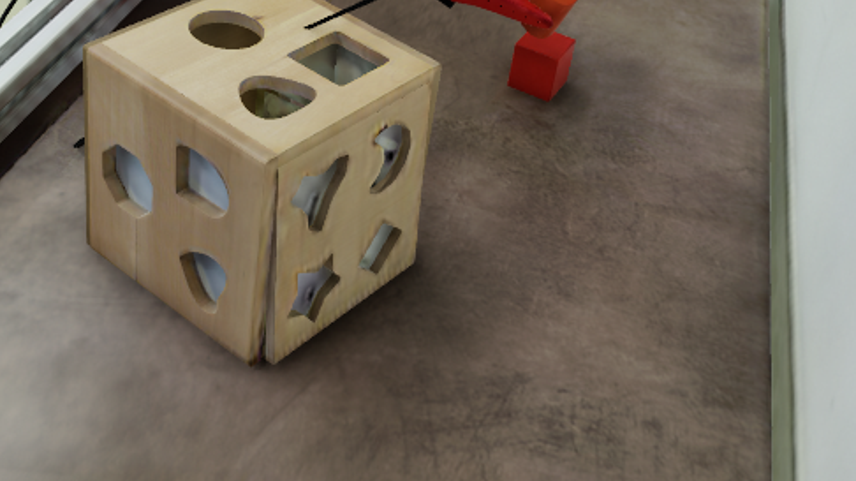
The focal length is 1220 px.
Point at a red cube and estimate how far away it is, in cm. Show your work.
Position in the image: (538, 57)
Edge pixels: (512, 58), (568, 70)
Size in pixels = sqrt((568 - 512)^2 + (70 - 58)^2) = 57 px
Physical size: about 4.6 cm
Depth = focal length * physical size / size in pixels = 1220 * 4.6 / 57 = 98.5 cm
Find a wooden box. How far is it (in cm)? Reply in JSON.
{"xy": [175, 124], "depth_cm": 62.1}
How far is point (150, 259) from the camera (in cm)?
68.3
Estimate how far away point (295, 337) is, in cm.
67.1
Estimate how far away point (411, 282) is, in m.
0.74
